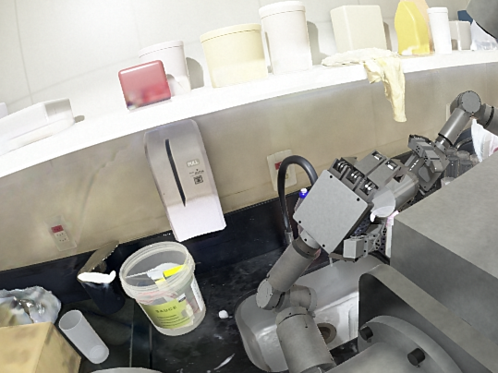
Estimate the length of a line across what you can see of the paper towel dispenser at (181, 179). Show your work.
Real span ≈ 14.2 cm
Opposite edges: (156, 187), (211, 171)
Span in the image = √((211 − 156)² + (187 − 171)²) = 57 px
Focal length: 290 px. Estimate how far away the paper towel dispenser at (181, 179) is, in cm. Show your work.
Distance from the camera = focal length × real span / span in the image = 290 × 14.2 / 57 = 72.2 cm
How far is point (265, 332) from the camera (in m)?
0.764
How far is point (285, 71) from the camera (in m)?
0.569
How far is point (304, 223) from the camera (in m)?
0.465
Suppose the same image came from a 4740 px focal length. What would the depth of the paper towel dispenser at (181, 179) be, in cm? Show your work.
Distance from the camera = focal length × real span / span in the image = 4740 × 14.2 / 57 = 1180.8 cm
